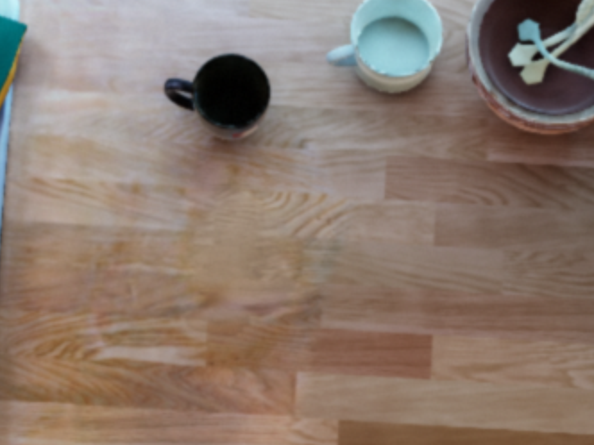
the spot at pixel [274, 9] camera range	3.03 m
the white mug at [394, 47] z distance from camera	3.02 m
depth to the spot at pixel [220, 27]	3.02 m
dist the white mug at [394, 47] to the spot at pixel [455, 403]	0.41 m
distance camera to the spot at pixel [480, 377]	2.94 m
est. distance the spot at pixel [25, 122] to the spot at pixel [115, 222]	0.15 m
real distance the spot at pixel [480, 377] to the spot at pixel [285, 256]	0.25 m
